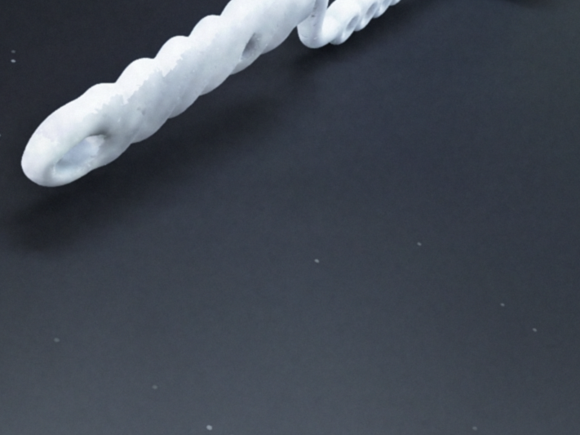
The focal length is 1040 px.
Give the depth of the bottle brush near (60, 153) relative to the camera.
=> 0.218 metres
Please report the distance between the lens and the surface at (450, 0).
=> 0.402 metres
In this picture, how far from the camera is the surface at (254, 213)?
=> 0.262 metres
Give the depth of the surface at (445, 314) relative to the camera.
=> 0.258 metres
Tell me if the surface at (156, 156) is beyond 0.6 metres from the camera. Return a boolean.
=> False
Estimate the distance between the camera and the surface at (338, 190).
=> 0.282 metres
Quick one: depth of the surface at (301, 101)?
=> 0.310 metres
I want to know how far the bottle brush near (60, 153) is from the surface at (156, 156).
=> 0.049 metres
